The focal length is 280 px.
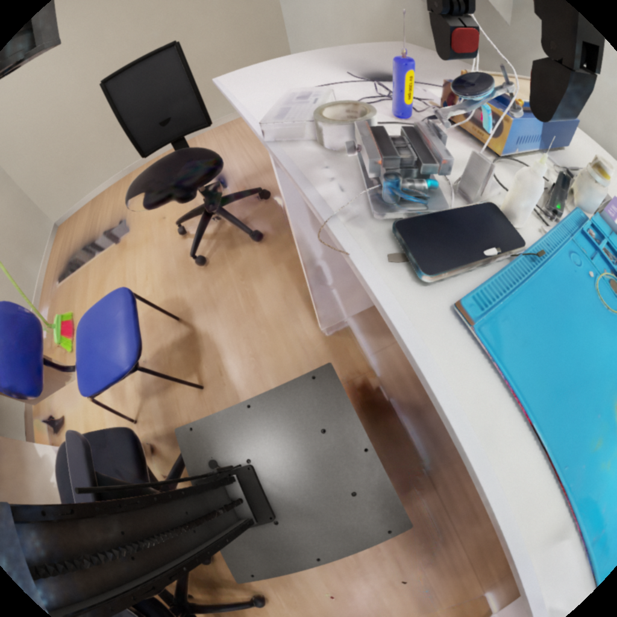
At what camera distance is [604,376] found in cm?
17.5

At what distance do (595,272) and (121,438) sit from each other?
1.095 metres

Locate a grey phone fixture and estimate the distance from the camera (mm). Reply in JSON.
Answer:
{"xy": [412, 161], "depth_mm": 288}

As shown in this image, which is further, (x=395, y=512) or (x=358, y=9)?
(x=358, y=9)

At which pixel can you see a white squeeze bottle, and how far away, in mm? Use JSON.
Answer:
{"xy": [524, 181], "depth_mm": 228}

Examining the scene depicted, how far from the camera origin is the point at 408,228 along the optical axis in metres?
0.287

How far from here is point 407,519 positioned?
1.719 feet

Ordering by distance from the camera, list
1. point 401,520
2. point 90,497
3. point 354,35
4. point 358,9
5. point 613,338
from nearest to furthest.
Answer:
1. point 613,338
2. point 90,497
3. point 401,520
4. point 358,9
5. point 354,35

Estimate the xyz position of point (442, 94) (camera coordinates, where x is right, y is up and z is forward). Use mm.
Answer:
(256, 410, 373)

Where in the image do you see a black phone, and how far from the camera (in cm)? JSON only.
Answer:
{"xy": [443, 234], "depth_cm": 27.8}

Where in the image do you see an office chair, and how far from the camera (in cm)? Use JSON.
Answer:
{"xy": [144, 101], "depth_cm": 99.7}

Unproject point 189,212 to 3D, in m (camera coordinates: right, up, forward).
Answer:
(-0.721, 0.582, 1.503)

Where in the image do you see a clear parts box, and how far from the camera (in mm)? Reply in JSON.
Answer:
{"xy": [292, 111], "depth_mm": 410}

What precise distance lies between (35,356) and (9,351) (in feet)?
0.420

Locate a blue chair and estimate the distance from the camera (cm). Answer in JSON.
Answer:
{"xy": [109, 321], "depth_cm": 91.5}

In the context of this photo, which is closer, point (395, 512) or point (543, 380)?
point (543, 380)

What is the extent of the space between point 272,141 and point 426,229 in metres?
0.332

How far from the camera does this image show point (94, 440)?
616mm

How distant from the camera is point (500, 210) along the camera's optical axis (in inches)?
11.34

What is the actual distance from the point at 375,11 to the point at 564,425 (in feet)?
5.931

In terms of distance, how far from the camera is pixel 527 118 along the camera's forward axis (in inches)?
10.67

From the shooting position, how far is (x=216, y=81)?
749mm

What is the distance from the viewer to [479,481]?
0.180 metres
